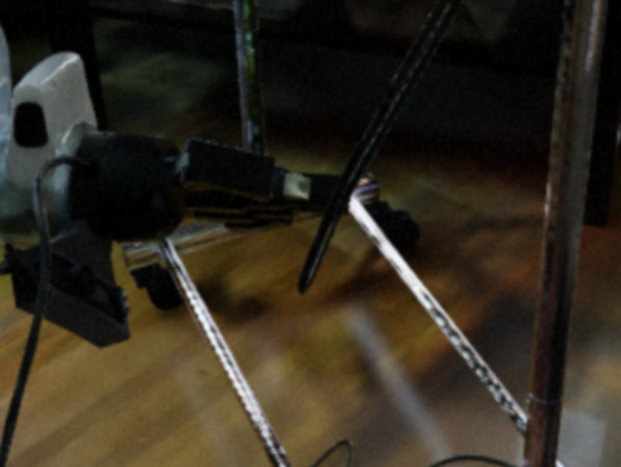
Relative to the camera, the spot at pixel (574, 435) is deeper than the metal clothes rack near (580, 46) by 0.69 metres.
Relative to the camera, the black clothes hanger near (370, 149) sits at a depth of 0.78 metres.
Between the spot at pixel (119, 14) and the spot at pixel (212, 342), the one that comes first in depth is the spot at pixel (212, 342).
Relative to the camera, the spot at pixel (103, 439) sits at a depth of 1.43 metres.
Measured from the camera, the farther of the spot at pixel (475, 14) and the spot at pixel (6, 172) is the spot at pixel (475, 14).
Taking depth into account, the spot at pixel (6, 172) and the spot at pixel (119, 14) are 1.16 metres apart.
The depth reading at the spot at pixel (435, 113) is 2.01 metres.
